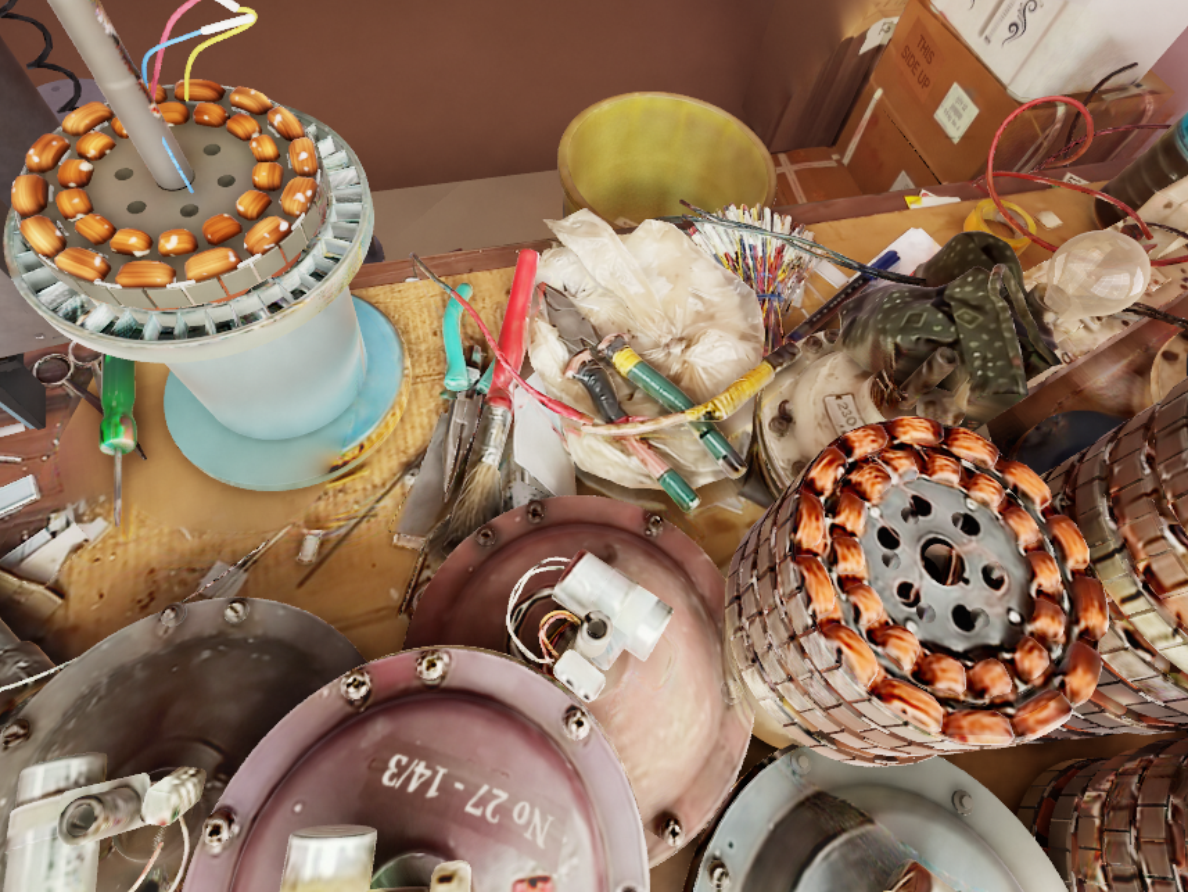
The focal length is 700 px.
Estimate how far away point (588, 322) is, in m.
0.49
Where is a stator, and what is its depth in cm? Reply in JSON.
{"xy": [879, 599], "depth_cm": 25.0}
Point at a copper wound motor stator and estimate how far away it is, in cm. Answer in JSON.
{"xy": [147, 217], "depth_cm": 29.5}
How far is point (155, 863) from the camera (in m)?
0.28
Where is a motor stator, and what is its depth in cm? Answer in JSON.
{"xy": [1145, 619], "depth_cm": 26.4}
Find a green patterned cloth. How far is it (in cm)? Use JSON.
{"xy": [983, 280], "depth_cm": 38.9}
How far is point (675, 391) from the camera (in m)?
0.45
